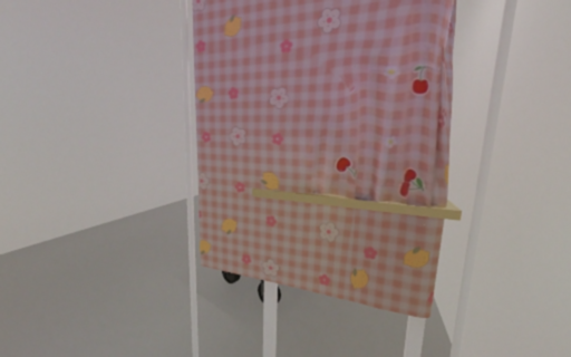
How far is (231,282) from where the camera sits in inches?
60.22
